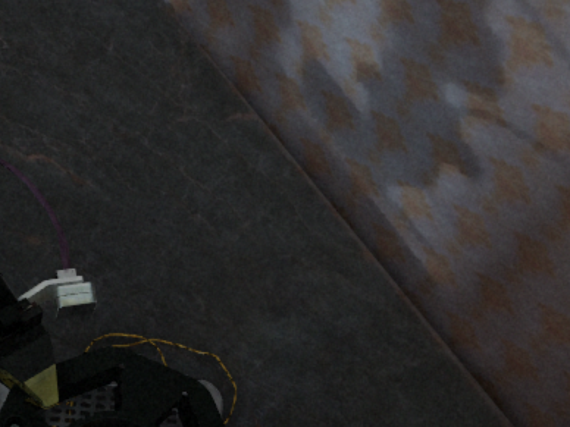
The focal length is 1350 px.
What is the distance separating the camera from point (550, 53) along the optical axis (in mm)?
1255

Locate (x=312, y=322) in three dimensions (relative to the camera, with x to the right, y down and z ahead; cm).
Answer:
(3.4, 13.5, 168.3)

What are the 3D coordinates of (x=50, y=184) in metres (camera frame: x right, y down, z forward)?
(-0.293, -0.037, 1.683)

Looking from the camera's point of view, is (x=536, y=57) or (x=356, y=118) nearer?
(x=536, y=57)

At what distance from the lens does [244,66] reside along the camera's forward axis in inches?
69.42

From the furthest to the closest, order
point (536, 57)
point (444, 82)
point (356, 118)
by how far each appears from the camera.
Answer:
point (356, 118)
point (444, 82)
point (536, 57)

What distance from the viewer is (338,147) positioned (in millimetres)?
1681

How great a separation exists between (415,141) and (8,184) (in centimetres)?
51.3

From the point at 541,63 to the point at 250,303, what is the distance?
1.812 feet

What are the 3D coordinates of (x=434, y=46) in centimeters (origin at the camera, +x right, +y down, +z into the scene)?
(15.2, -17.1, 139.3)

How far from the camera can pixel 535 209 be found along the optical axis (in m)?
1.410

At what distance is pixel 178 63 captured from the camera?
5.873 ft

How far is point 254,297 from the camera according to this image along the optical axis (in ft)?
5.513

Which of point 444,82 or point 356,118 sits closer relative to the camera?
point 444,82

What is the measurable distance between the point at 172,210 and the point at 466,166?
41.3cm

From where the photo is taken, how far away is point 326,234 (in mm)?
1736

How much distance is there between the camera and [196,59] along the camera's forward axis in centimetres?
179.8

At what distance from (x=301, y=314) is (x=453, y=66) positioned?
1.421ft

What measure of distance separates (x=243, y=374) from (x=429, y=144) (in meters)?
0.369

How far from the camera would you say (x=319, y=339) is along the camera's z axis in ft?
5.498

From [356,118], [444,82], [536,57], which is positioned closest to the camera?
[536,57]

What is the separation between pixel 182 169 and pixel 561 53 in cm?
62.6
